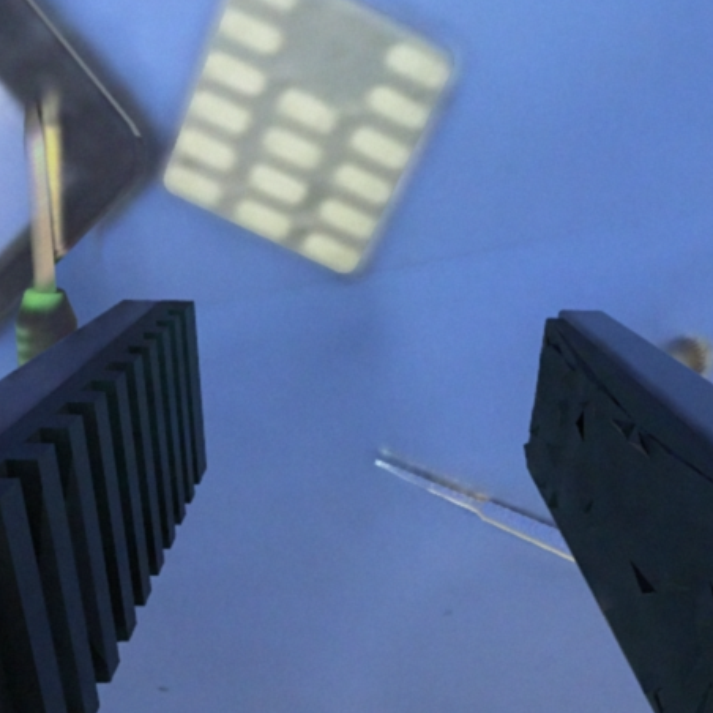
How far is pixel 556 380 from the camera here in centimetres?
6.6

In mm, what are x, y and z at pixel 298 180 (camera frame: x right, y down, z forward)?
(-11, -36, 111)

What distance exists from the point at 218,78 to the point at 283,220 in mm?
29

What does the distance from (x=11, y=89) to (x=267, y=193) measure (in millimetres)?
52

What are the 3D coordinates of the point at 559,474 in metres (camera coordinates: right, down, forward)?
(0.024, 0.014, 0.065)

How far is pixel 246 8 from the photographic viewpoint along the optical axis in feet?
0.332

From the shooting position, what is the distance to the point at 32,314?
4.49 inches

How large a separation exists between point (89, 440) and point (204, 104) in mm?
85

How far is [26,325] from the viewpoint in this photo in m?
0.114

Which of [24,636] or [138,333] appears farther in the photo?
[138,333]

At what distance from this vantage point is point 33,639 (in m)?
0.037

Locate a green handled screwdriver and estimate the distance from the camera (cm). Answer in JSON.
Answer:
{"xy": [52, 308], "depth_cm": 11.5}

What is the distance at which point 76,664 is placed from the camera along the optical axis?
0.140 feet

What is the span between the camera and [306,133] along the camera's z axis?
107mm

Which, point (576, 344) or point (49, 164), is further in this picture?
point (49, 164)

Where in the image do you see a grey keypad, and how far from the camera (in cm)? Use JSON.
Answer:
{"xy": [305, 174], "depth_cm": 11.0}

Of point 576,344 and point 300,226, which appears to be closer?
point 576,344

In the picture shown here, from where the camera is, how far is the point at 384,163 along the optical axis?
4.25 inches

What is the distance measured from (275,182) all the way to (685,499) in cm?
9.4
